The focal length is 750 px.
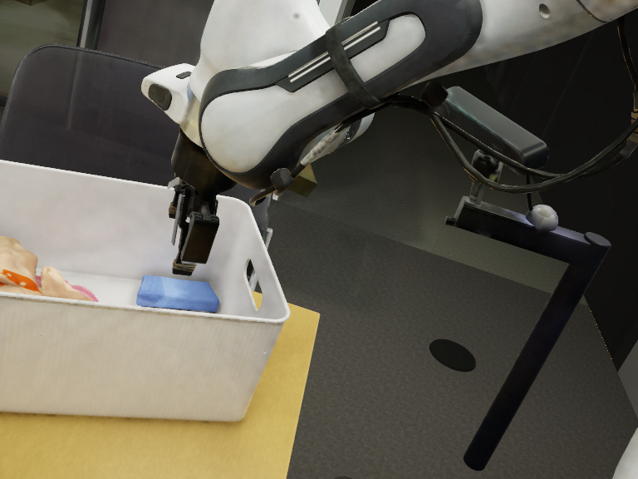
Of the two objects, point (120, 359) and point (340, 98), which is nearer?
point (340, 98)

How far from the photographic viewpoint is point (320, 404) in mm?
2583

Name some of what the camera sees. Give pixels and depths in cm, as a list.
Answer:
- blue sponge (153, 293): 101.9 cm

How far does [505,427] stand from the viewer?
979mm

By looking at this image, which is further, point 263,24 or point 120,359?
point 120,359

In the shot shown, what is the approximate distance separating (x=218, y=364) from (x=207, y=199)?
187 mm

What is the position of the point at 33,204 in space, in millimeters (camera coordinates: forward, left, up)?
(973, 371, 46)

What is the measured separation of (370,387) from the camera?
276.2cm

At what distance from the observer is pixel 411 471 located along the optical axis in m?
2.436

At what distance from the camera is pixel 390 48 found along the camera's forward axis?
1.690 feet

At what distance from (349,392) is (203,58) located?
2.137m

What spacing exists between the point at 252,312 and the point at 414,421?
1865mm

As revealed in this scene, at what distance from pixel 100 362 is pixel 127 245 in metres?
0.283

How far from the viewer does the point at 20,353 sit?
0.755 m

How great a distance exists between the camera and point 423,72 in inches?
20.29

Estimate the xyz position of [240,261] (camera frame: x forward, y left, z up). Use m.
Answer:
(1.020, 0.107, -0.030)

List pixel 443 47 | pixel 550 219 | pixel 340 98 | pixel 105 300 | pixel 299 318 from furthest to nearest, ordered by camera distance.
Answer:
pixel 299 318, pixel 105 300, pixel 550 219, pixel 340 98, pixel 443 47

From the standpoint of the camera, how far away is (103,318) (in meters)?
0.757
